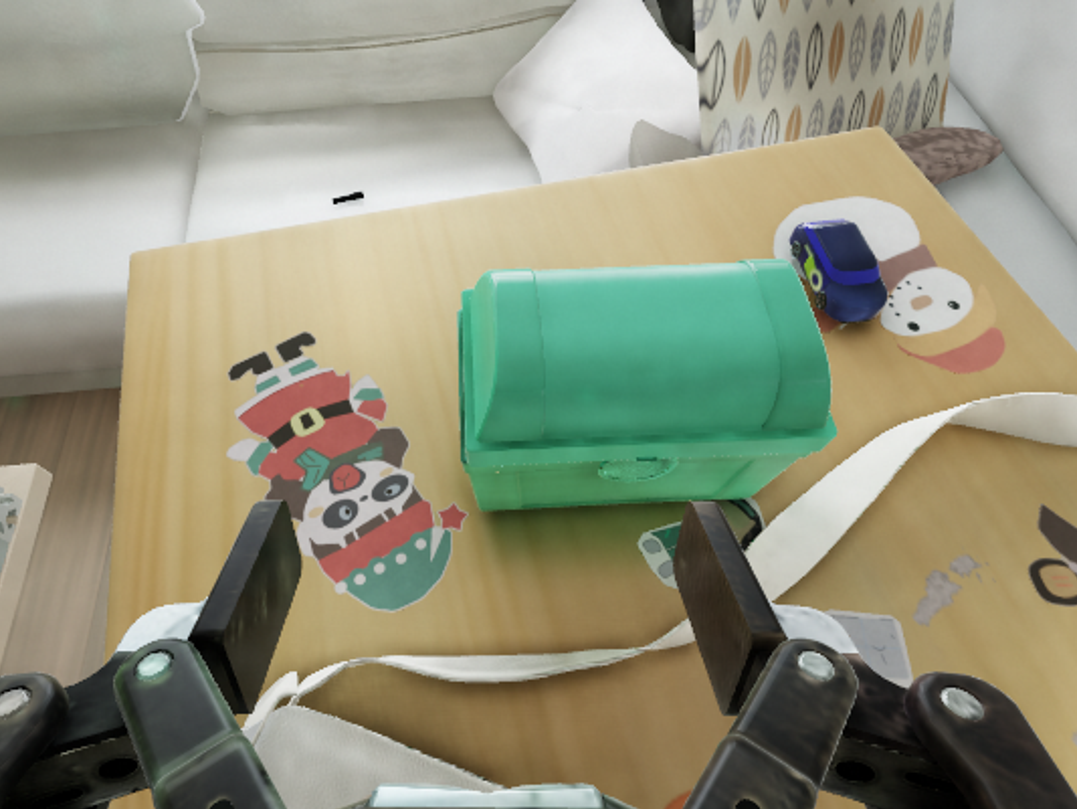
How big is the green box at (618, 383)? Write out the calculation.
Actual size: about 12.9 cm
Edges: (458, 391), (830, 373)
Size in pixels = sqrt((830 - 458)^2 + (391 - 373)^2) = 372 px
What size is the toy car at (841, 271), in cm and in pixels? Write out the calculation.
Actual size: about 6.3 cm
Edges: (816, 221), (866, 321)
Size in pixels = sqrt((866 - 816)^2 + (321 - 221)^2) = 112 px
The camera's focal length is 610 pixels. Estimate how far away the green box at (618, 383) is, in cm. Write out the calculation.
Depth = focal length * actual size / size in pixels = 610 * 12.9 / 372 = 21.2 cm
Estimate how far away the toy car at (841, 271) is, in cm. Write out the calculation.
Depth = focal length * actual size / size in pixels = 610 * 6.3 / 112 = 34.3 cm
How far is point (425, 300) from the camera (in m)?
0.347
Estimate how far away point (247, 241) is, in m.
0.371
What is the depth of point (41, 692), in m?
0.088
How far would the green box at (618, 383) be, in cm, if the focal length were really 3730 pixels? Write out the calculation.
Depth = focal length * actual size / size in pixels = 3730 * 12.9 / 372 = 129.3 cm
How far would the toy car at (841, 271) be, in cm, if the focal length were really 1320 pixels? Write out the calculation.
Depth = focal length * actual size / size in pixels = 1320 * 6.3 / 112 = 74.2 cm
